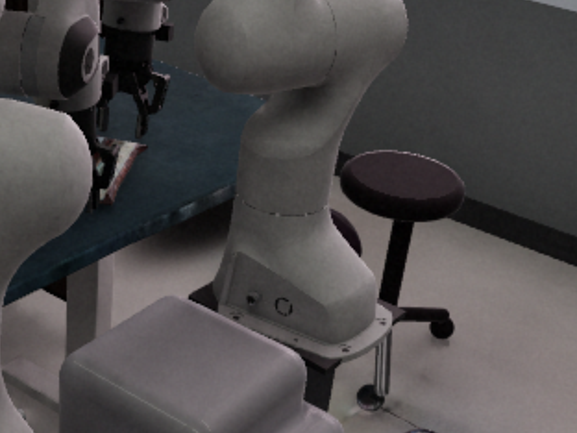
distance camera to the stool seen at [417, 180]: 2.3 m
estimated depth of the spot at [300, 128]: 1.2 m
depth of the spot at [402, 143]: 3.2 m
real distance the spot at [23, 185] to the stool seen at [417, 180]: 1.6 m
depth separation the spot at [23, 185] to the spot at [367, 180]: 1.5 m
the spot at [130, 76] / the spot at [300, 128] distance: 0.5 m
